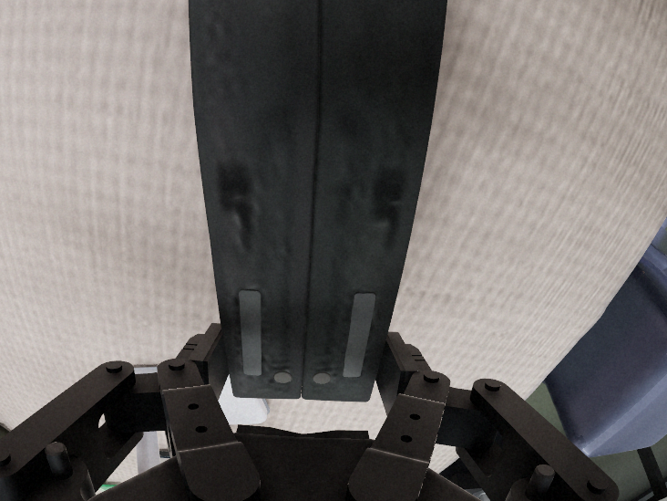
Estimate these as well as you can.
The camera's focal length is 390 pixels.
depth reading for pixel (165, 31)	0.125 metres
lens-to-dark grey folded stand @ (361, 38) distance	0.082 metres
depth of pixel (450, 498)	0.062 metres
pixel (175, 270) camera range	0.194 metres
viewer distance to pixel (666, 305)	0.294 metres
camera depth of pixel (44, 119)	0.138 metres
